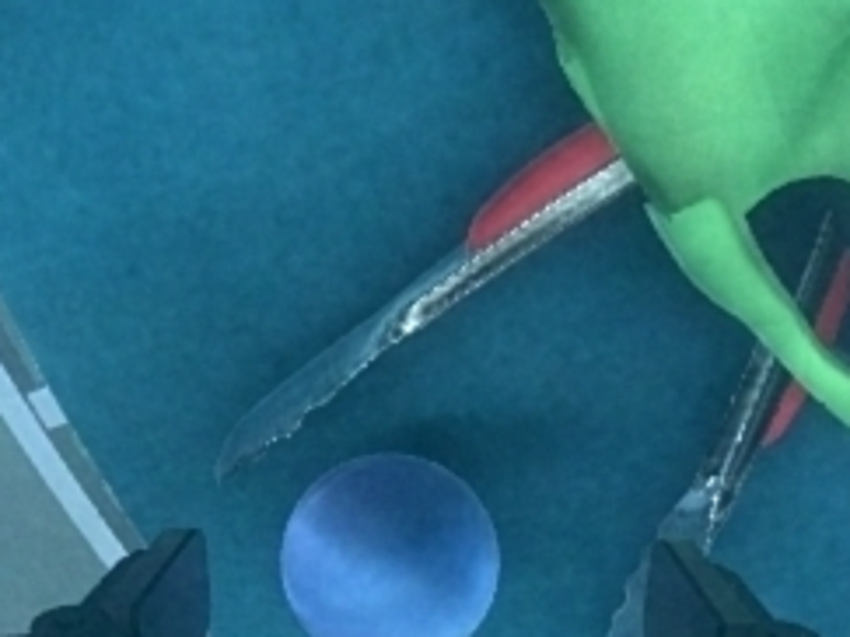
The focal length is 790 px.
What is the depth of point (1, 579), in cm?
152.8
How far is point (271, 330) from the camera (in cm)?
22.0
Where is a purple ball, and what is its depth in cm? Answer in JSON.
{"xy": [400, 565], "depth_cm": 18.8}
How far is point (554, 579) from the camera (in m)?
0.252
